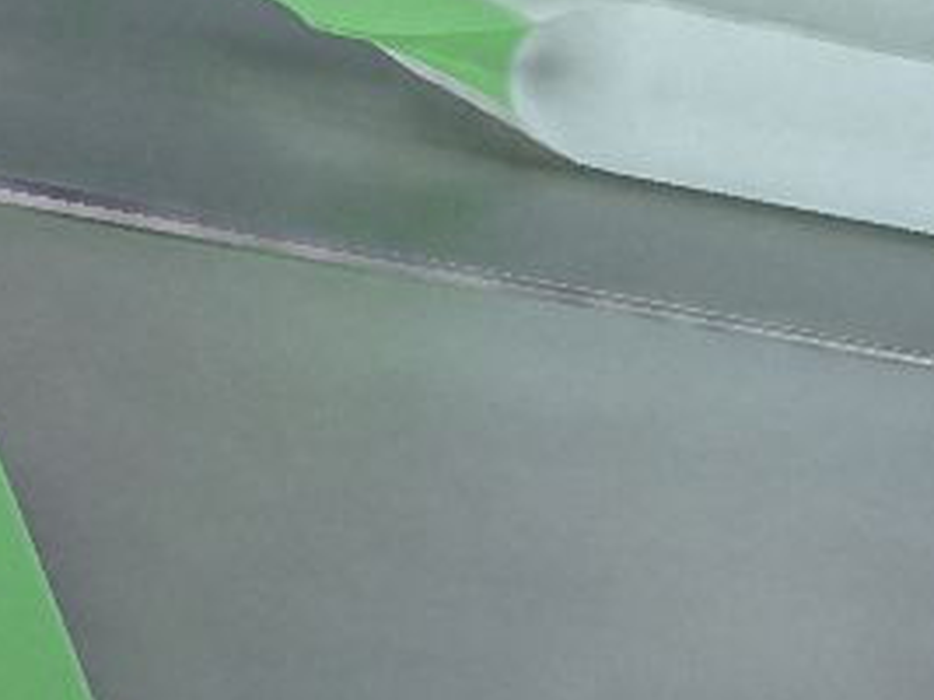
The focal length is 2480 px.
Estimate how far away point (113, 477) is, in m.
0.21
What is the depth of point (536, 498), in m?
0.23
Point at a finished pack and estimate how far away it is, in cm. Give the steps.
Position in the image: (883, 113)
Endpoints: (742, 195), (781, 24)
Span in pixels = sqrt((781 - 742)**2 + (195 - 24)**2) = 175 px
Real span ~ 3.4 cm
Distance from the camera = focal length * real span / span in pixels = 2480 * 3.4 / 175 = 48.2 cm
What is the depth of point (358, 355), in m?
0.28
